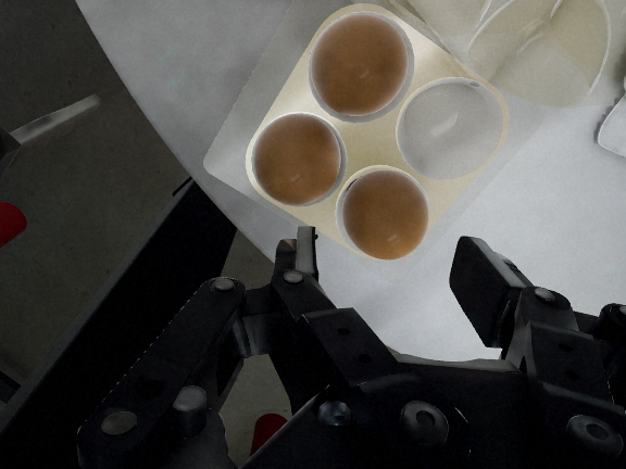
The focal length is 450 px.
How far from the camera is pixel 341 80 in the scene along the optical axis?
0.583 feet

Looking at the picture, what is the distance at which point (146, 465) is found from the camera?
7.4cm

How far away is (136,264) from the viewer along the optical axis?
299 millimetres

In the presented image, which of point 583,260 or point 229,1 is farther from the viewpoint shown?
point 583,260

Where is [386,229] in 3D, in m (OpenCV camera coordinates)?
(0.032, -0.002, 0.202)

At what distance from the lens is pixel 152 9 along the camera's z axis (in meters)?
0.218

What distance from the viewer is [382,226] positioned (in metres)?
0.203

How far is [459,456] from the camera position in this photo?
0.219ft

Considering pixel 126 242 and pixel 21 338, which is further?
pixel 21 338

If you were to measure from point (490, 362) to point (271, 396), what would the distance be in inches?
47.85

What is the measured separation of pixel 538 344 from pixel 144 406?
0.079 meters

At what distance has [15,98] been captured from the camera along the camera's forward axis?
0.900m

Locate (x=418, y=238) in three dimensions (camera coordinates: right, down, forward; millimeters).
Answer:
(47, 2, 209)

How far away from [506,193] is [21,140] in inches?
9.39

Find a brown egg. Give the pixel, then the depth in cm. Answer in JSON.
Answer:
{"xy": [384, 205], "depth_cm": 20.5}

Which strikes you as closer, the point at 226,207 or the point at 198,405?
the point at 198,405

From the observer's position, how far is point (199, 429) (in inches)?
3.15

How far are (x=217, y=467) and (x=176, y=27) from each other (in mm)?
212
